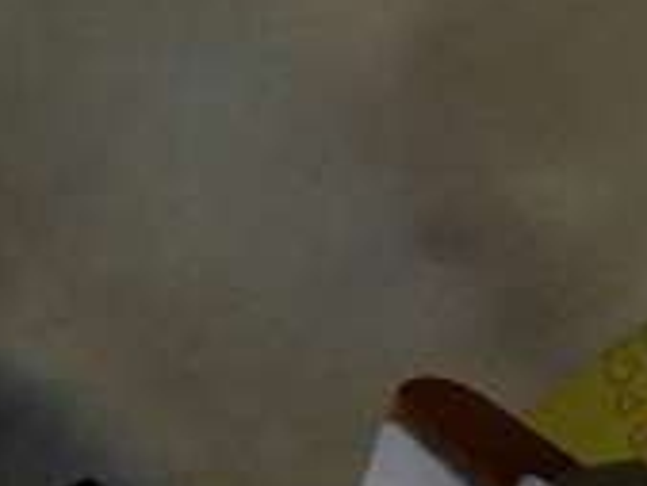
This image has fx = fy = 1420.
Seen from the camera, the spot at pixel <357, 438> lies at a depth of 1.44 meters.
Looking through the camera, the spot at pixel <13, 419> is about 1.36 meters away.
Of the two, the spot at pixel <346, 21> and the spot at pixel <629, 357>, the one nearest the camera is the spot at pixel <346, 21>.
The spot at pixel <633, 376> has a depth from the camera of 1.35 meters.
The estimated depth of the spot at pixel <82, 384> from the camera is 1.34 meters.
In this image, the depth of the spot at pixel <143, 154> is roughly 1.17 meters.
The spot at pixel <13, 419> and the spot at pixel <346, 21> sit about 0.52 meters from each other.
